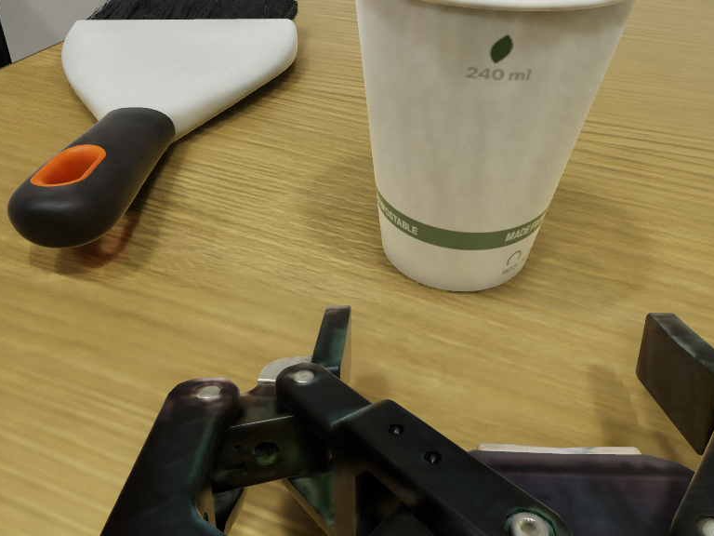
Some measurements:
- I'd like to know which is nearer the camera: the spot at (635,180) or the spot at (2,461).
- The spot at (2,461).
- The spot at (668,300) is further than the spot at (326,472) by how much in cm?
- ~8.2cm.
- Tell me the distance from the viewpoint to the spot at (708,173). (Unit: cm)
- ~26.6cm.
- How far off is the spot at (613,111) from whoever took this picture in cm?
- ~31.8cm.
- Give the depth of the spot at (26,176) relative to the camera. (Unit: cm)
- ~27.0cm.
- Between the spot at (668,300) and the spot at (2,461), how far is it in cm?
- ~22.9cm.
